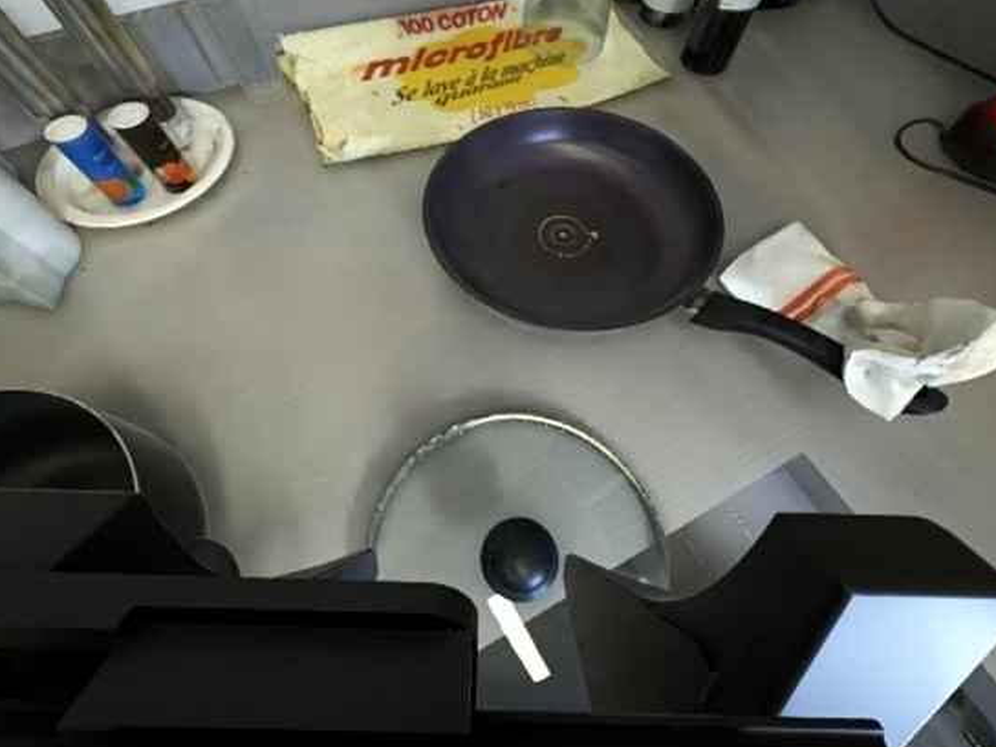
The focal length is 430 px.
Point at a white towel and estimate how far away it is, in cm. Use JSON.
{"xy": [768, 277], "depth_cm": 45.5}
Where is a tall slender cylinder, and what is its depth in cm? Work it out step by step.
Location: (81, 0)
Edge pixels: (75, 43), (113, 13)
Size in the image = √((113 - 75)² + (43 - 13)²) = 48 px
True size ≈ 5.0 cm
Depth = focal length · true size / size in the image = 430 · 5.0 / 48 = 44.8 cm
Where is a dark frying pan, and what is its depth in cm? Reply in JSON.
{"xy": [535, 227], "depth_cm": 50.3}
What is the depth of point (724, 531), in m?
0.642
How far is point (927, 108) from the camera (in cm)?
61.1
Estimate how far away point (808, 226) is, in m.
0.517
